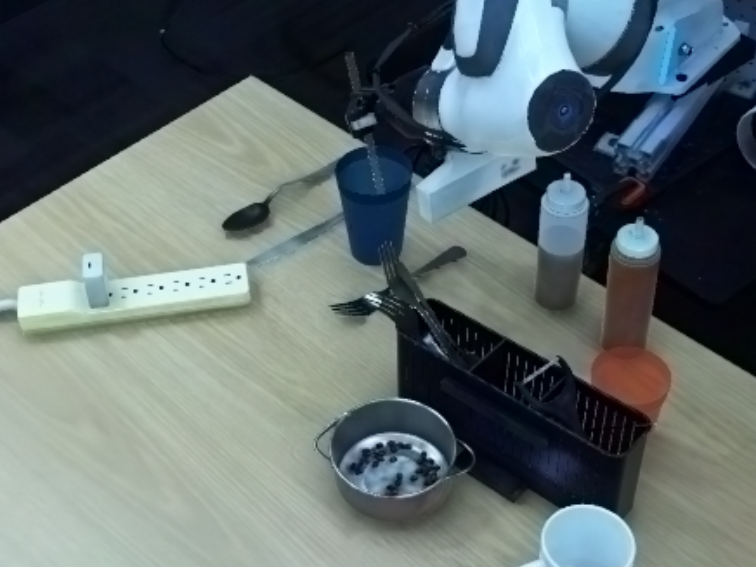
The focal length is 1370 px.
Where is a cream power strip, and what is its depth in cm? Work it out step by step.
Position in the image: (137, 295)
Endpoints: (17, 312), (247, 282)
Span in the image = √((247 − 17)² + (312 − 282)²) = 232 px
Real span ≈ 25.3 cm
Distance from the camera = focal length × real span ÷ span in the image = 1370 × 25.3 ÷ 232 = 149.4 cm
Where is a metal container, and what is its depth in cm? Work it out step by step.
Position in the image: (418, 432)
Endpoints: (346, 411), (440, 504)
Span in the image = √((440 − 346)² + (504 − 411)²) = 132 px
Real span ≈ 12.6 cm
Distance from the camera = focal length × real span ÷ span in the image = 1370 × 12.6 ÷ 132 = 130.8 cm
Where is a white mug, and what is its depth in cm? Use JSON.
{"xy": [602, 550], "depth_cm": 121.1}
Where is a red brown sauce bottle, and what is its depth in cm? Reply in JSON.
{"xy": [628, 304], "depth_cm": 136.5}
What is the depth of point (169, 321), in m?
1.513
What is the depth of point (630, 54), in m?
1.230
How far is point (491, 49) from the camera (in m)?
1.178
